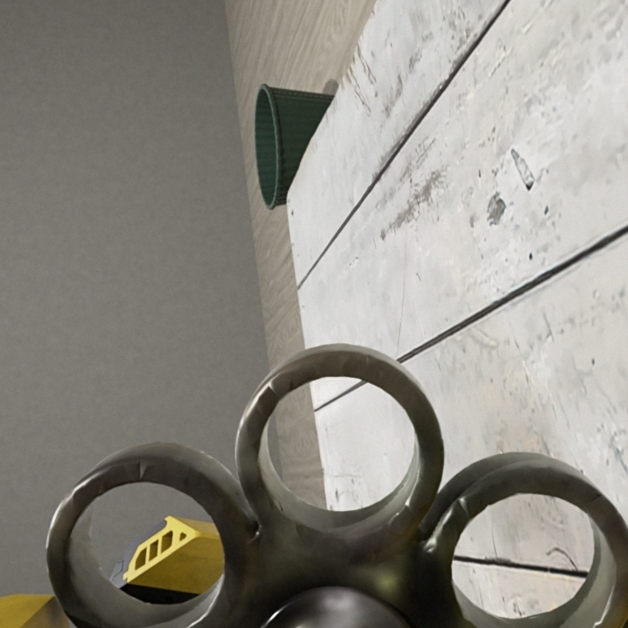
Input: the spot at pixel <608, 365> or the spot at pixel <364, 441> nearer to camera
Reply in plain English.
Output: It's the spot at pixel <608, 365>.
Input: Please report the distance between the lens and the spot at pixel <541, 400>. Reply in plain English.
Output: I'd say 0.284m.
Input: How far away does the spot at pixel <480, 131> sit from the point where this was shot? Reply in plain English.
Output: Approximately 0.309m.
Input: is the spot at pixel <284, 573> nearer to camera compared to the spot at pixel <476, 529>
Output: Yes
Input: Say how far the spot at pixel <608, 365> is from the spot at pixel <284, 573>. Reply in plain English.
Output: About 0.178m.
